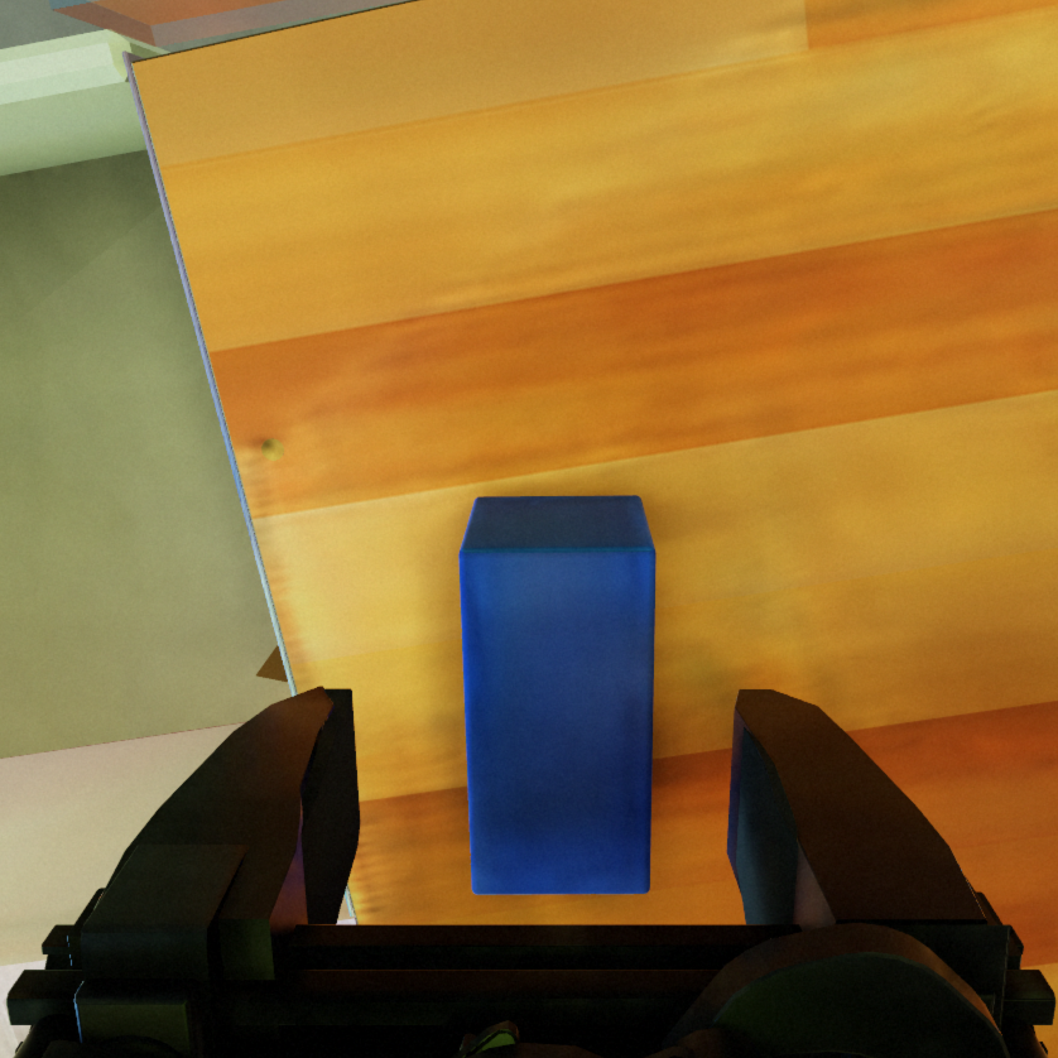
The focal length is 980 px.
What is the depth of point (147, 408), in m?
0.264
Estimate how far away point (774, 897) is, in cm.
10.8
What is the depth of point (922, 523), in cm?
17.4
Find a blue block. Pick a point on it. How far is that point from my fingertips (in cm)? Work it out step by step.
Where the fingertips would meet: pixel (543, 765), depth: about 14.1 cm
Blue block: pixel (564, 798), depth: about 15.6 cm
Forward = object depth - fingertip depth = 15.6 - 14.1 = 1.5 cm
Right of the fingertips: about 0.3 cm
Down from the fingertips: about 1.0 cm
Total distance = sqrt(forward^2 + right^2 + down^2) = sqrt(1.5^2 + 0.3^2 + 1.0^2) = 1.8 cm
